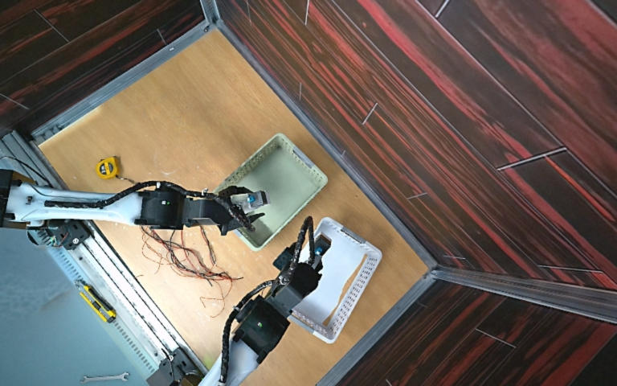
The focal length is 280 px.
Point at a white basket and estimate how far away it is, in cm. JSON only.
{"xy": [341, 267], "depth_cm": 87.9}
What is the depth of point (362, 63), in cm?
52.4
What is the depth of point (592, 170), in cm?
33.5
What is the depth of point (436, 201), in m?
0.661
